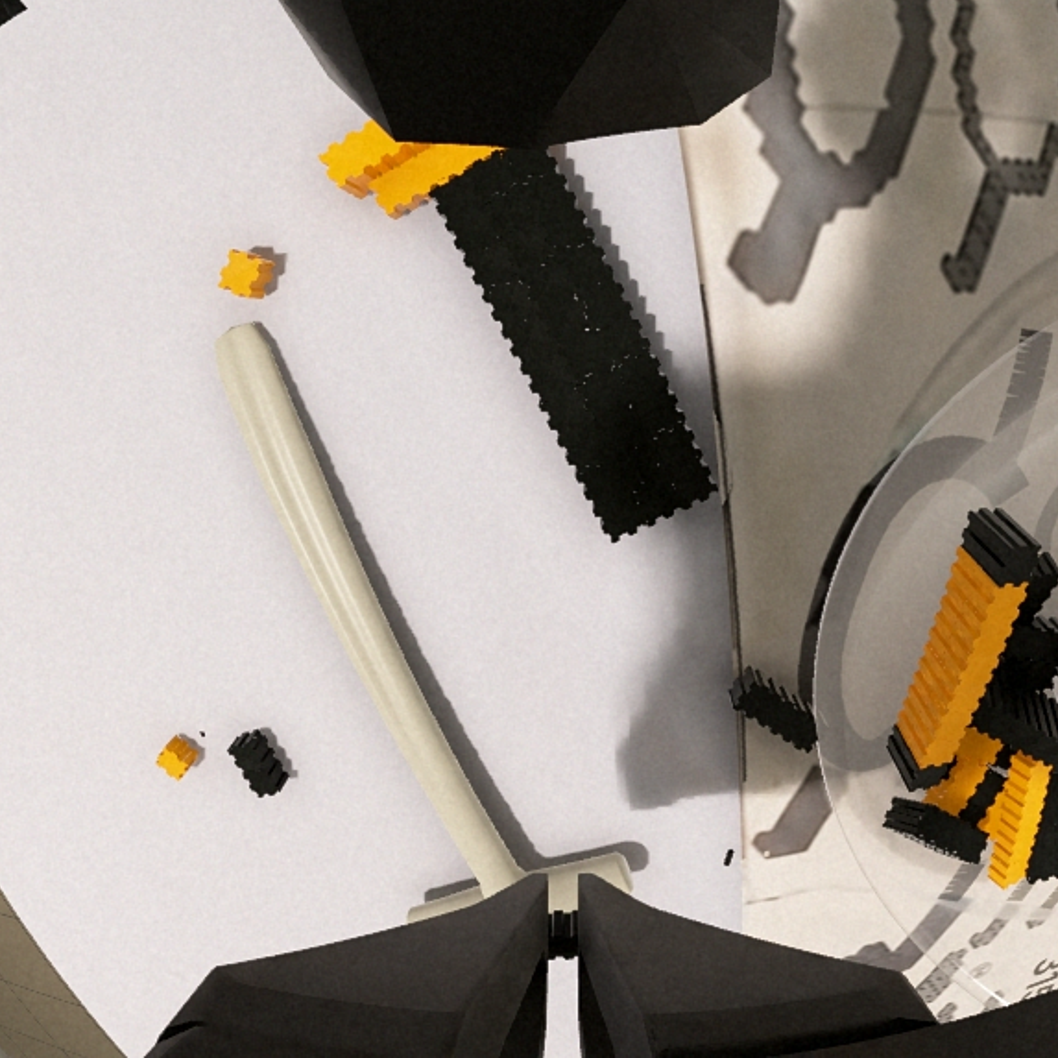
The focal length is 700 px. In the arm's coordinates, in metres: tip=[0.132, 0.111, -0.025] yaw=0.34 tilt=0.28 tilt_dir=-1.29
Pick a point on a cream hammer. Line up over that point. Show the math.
Cream hammer: pixel (303, 514)
Going straight down, the gripper lands at: (566, 796)
Offset right in the picture ~ -0.044 m
Offset up in the picture ~ 0.061 m
Picture right, in the arm's axes = (cos(yaw), sin(yaw)) = (cos(0.34), sin(0.34)) = (0.943, 0.333)
Picture up, in the arm's axes = (-sin(yaw), cos(yaw)) = (-0.333, 0.943)
Move = offset right * picture right + offset up * picture up = -0.044 * (0.943, 0.333) + 0.061 * (-0.333, 0.943) = (-0.062, 0.043) m
New position = tip + move = (0.132, 0.111) + (-0.062, 0.043) = (0.070, 0.154) m
Distance to move = sqrt((-0.062)**2 + 0.043**2) = 0.075 m
Lined up before the move (within 0.02 m)? 0.075 >= 0.02, so no
